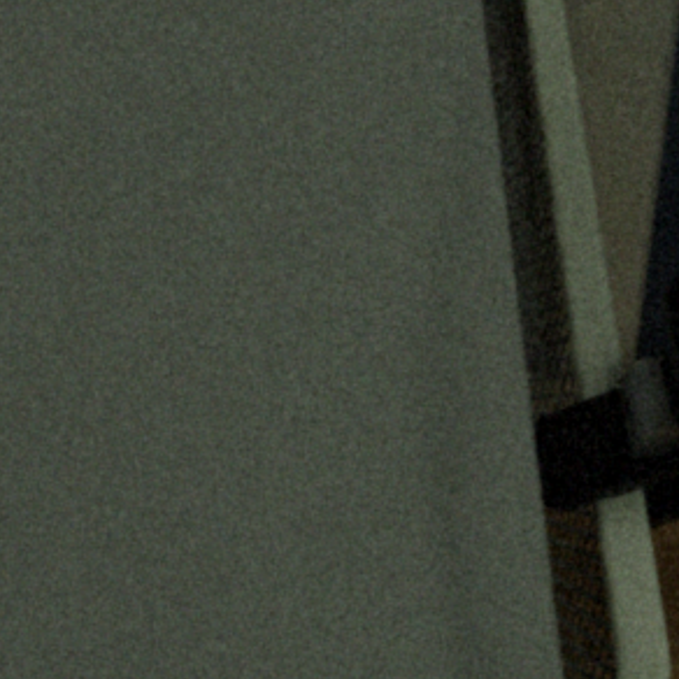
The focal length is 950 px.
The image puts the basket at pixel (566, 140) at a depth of 0.252 metres.
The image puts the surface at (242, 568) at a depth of 0.146 metres.
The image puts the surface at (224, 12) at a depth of 0.207 metres.
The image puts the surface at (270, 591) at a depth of 0.143 metres.
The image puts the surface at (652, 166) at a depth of 0.741 metres.
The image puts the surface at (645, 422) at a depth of 0.182 metres.
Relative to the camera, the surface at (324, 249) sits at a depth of 0.172 metres.
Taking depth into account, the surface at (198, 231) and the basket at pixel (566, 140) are 0.115 metres apart.
